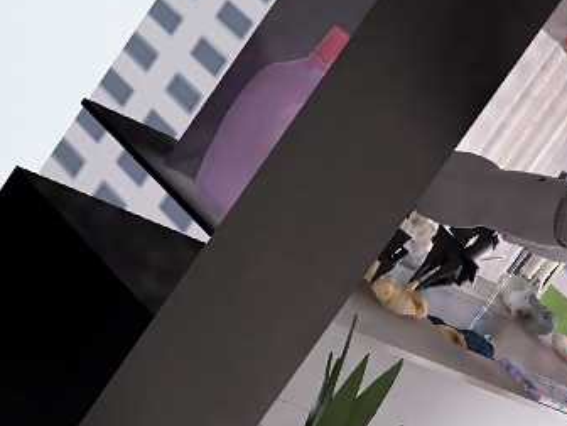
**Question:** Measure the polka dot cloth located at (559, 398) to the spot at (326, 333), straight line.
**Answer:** about 0.60m

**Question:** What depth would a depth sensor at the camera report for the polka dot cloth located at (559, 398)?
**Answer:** about 4.32m

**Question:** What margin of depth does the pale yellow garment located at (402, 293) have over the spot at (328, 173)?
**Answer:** about 0.62m

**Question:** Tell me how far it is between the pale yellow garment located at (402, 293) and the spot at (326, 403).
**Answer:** about 0.72m

